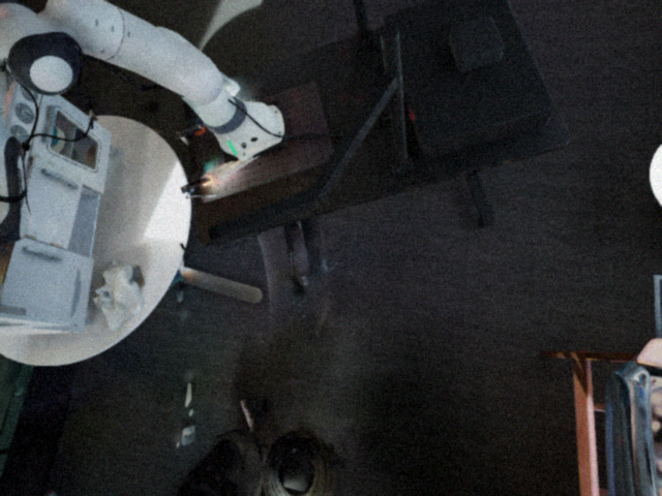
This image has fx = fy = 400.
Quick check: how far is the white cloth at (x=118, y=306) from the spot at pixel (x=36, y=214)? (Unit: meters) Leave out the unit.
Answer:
0.38
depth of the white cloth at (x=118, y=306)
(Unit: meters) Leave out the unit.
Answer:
1.37
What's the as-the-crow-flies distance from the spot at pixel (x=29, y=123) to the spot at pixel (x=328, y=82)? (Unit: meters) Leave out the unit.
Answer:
0.92
